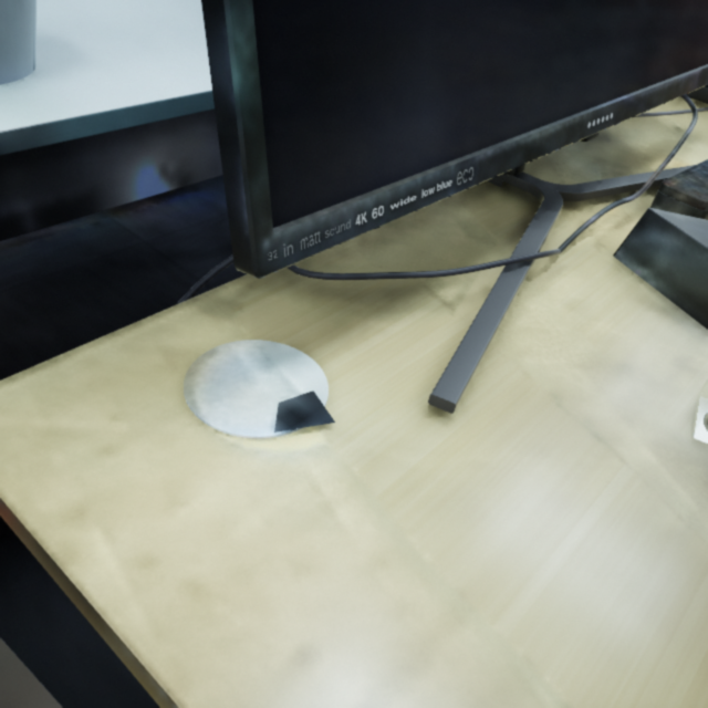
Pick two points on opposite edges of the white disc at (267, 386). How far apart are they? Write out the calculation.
Actual size ~ 7.7 cm
Edge pixels: (185, 401), (326, 376)
Size in pixels = sqrt((326 - 185)**2 + (401 - 376)**2) = 143 px
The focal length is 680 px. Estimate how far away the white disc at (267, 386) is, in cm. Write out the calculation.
Distance from the camera = focal length * actual size / size in pixels = 680 * 7.7 / 143 = 36.6 cm
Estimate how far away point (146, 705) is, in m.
0.979
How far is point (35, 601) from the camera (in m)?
1.077
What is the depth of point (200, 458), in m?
0.324
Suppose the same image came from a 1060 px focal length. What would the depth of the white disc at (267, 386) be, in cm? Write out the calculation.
Distance from the camera = focal length * actual size / size in pixels = 1060 * 7.7 / 143 = 57.1 cm
